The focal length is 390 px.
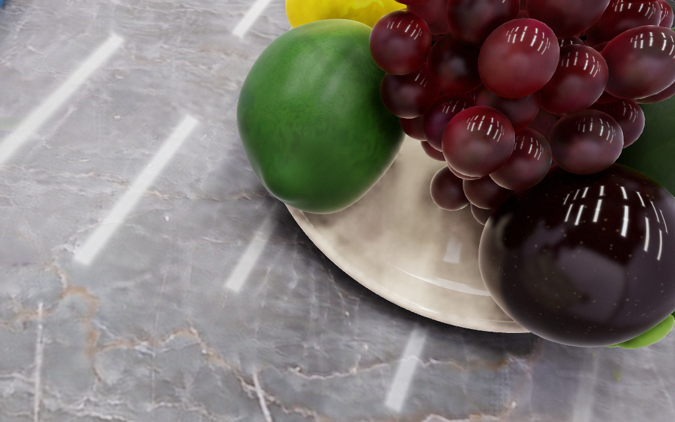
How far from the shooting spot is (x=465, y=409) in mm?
151

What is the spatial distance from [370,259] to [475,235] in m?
0.051

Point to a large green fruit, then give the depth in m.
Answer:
(332, 100), 0.120 m

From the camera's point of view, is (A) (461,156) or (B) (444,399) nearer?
(A) (461,156)

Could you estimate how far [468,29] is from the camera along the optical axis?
0.324 ft

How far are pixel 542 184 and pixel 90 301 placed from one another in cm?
17.5

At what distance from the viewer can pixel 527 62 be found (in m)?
0.089

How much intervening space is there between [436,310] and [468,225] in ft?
0.155

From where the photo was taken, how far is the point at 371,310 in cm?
16.4

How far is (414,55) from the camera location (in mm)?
107

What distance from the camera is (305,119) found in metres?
0.120

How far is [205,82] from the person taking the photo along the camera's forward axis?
8.14 inches

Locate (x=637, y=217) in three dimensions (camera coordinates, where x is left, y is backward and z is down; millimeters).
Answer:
(-82, -106, 2)

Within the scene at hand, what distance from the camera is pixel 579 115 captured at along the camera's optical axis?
4.45 inches

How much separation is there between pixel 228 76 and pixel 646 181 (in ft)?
0.620

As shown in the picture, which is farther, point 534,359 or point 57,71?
point 57,71

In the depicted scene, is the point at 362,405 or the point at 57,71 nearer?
the point at 362,405

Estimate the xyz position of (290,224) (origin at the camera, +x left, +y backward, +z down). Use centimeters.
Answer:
(2.2, -17.7, 0.6)
